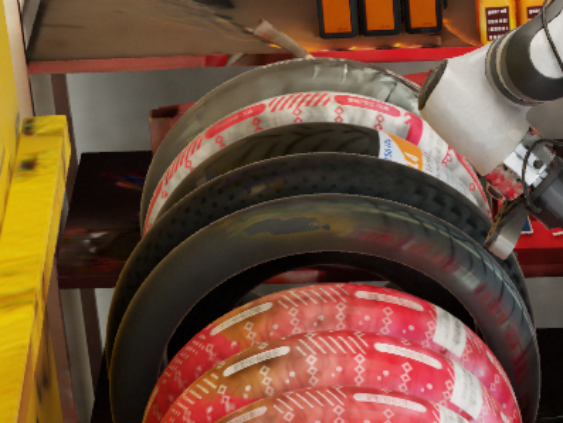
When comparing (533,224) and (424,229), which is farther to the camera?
(533,224)

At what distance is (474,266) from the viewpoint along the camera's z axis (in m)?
3.879

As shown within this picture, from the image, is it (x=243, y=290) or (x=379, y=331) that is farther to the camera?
(x=243, y=290)

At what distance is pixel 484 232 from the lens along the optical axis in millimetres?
3951

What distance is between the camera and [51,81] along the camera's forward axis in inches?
195.76

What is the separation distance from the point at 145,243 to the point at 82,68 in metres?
0.616

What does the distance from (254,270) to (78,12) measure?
0.774 m

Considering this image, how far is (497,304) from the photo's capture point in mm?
3904

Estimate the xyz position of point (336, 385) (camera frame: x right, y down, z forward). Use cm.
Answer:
(6.8, 21.4, 365.1)

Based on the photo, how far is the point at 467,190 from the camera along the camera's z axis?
4.227 metres

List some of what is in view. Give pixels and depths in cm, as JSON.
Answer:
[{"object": "black tire", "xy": [177, 278], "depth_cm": 387.4}]

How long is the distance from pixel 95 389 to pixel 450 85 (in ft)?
5.872

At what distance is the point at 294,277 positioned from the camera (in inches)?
184.25

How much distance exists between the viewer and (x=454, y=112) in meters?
3.635

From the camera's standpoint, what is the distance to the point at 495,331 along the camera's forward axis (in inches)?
154.54

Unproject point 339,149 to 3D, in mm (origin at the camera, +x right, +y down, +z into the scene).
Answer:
(81, -86, 4133)

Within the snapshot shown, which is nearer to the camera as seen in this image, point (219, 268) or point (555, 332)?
point (219, 268)

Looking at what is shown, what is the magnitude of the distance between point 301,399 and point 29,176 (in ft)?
1.778
